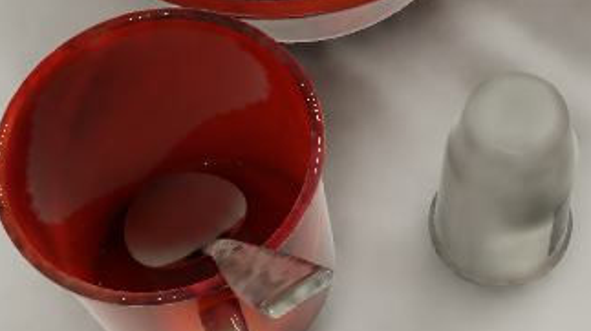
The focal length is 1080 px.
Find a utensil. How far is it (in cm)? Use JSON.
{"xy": [183, 209], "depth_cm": 35.0}
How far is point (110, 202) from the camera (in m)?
0.354
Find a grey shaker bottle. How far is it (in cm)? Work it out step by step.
Position in the image: (509, 236)
Edges: (441, 165), (572, 195)
Apparent size = sqrt((572 - 441)^2 + (195 - 165)^2) = 134 px
True size ≈ 3.9 cm
Distance from the camera = focal length * true size / apparent size = 1080 * 3.9 / 134 = 31.4 cm
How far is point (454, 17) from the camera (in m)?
0.384
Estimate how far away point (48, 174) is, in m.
0.310
